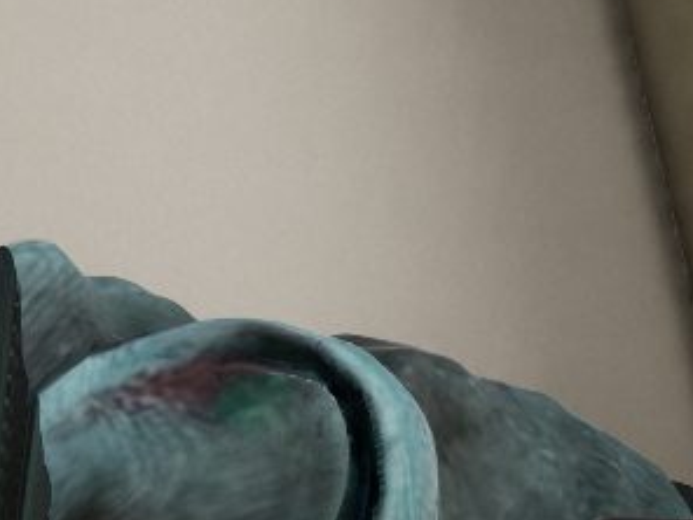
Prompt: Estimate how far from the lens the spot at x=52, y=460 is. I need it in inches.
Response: 6.7

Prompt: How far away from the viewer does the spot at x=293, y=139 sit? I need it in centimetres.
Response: 33.2

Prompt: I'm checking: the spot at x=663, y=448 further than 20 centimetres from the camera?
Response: yes

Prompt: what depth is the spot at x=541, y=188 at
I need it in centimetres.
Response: 34.7

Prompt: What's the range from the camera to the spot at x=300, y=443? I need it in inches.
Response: 6.6

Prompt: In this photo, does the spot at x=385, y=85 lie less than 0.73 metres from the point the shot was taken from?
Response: yes

